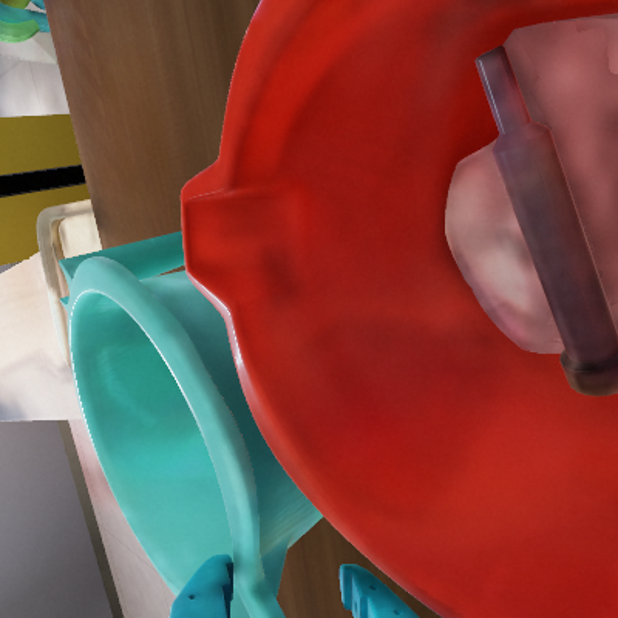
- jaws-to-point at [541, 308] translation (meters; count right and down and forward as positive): [0.079, -0.070, 0.022]
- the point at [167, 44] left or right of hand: left
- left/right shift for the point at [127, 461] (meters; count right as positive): -0.064
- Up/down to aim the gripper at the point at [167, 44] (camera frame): up
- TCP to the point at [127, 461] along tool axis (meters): 0.088
